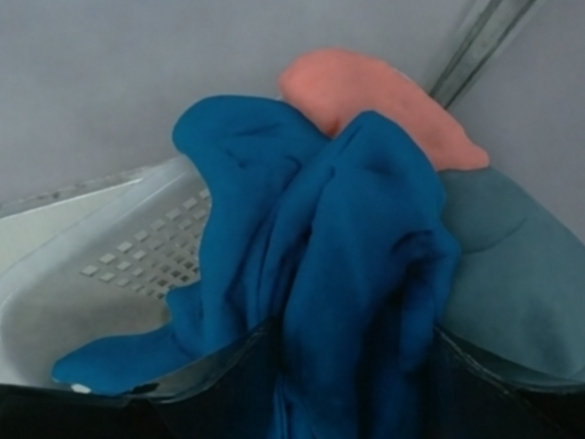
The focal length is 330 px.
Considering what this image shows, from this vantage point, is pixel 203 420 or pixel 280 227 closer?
pixel 203 420

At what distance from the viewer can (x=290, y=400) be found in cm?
13.2

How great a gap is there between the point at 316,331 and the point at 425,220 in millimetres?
56

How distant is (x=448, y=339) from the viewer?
9.5cm

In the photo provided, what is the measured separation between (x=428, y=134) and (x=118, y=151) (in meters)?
0.26

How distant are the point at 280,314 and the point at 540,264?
108 millimetres

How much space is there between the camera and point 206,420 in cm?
7.0

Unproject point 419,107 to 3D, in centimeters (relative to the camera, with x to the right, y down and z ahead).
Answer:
(6.9, -5.3, 17.2)

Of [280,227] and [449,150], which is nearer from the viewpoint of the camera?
[280,227]

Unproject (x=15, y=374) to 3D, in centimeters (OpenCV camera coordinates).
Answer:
(-12.1, 7.6, 17.2)

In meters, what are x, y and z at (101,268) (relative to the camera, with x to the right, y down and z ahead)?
(-0.097, 0.033, 0.206)

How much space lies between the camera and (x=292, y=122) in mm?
163

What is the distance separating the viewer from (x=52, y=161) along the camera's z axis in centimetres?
32.2

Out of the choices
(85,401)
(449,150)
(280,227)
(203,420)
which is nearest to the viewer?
(85,401)

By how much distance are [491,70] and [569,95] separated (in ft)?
0.29

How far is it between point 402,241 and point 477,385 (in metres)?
0.06

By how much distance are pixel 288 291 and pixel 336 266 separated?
0.03 meters

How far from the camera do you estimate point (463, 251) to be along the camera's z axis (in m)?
0.12

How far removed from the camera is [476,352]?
0.08 m

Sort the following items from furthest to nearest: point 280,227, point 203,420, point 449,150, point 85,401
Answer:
point 449,150, point 280,227, point 203,420, point 85,401

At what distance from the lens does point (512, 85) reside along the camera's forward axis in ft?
0.92

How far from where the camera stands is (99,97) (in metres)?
0.27

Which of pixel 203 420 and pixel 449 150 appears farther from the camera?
pixel 449 150
